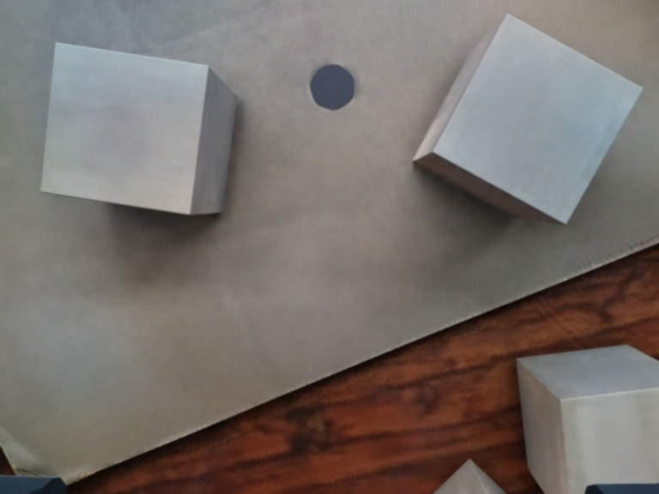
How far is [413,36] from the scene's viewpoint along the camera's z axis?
0.266 m

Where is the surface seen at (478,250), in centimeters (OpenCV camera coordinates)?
(7.4, 0.2, 27.6)

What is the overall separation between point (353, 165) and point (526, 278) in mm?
103

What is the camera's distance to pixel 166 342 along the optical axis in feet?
0.918

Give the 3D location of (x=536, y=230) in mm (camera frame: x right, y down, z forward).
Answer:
(103, -8, 274)

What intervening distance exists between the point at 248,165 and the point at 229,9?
0.248 ft

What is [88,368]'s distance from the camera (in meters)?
0.280

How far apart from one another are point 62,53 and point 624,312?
285 mm

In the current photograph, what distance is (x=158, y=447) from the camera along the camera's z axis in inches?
11.65

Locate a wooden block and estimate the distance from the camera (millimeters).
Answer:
(152,135), 215 millimeters

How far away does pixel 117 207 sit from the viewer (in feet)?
0.901

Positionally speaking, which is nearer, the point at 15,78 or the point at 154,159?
the point at 154,159

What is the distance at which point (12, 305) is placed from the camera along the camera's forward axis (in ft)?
0.912

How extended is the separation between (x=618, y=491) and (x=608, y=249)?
0.223m

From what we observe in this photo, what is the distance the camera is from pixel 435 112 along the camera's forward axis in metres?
0.269

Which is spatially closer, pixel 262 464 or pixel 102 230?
pixel 102 230

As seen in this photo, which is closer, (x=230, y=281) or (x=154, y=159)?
(x=154, y=159)

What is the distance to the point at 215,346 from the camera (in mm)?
280
